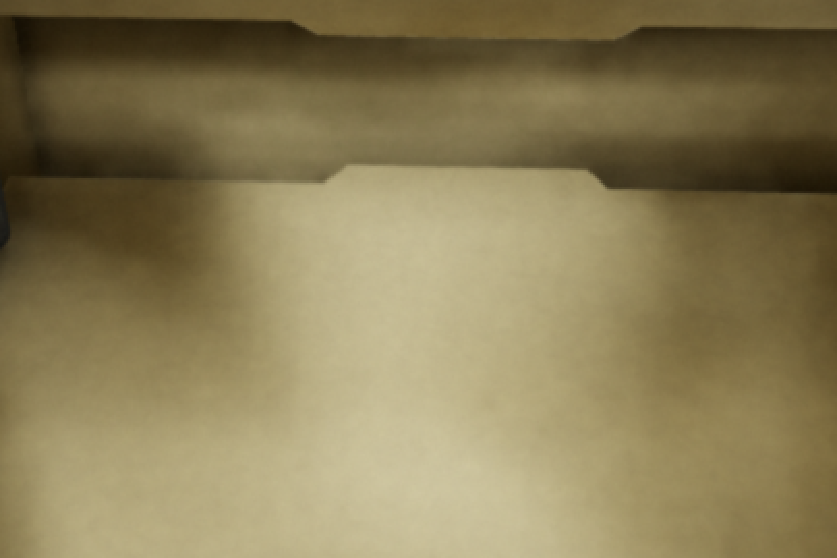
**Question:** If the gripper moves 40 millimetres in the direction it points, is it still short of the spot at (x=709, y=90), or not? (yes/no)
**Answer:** No.

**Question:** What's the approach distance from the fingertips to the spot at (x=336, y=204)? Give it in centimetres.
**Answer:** 0.6 centimetres.

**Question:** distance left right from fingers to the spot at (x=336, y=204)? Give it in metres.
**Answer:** 0.014 metres left.

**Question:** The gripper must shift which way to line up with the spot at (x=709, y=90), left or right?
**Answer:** Right.

